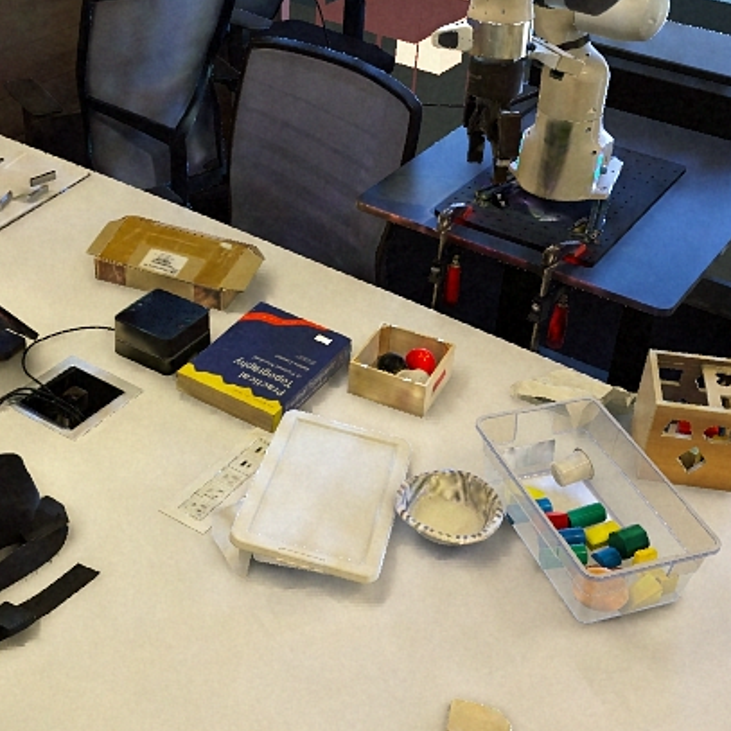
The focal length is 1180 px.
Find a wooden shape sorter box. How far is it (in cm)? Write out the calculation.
Location: (652, 412)
Edges: (710, 488), (727, 359)
Size in pixels = sqrt((727 - 710)^2 + (488 - 359)^2) = 130 px
Actual size: about 19.6 cm
Depth = focal length * actual size / size in pixels = 1180 * 19.6 / 130 = 177.9 cm
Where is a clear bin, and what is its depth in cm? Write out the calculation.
Location: (679, 530)
Edges: (528, 406), (664, 603)
Size in pixels = sqrt((664 - 528)^2 + (603 - 406)^2) = 239 px
Actual size: about 33.3 cm
Depth = focal length * actual size / size in pixels = 1180 * 33.3 / 239 = 164.4 cm
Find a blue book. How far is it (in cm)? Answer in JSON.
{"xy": [272, 340], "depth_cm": 195.0}
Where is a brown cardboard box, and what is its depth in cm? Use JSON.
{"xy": [135, 252], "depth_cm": 214.2}
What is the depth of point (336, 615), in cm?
152.9
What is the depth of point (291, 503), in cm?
163.5
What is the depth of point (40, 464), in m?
1.747
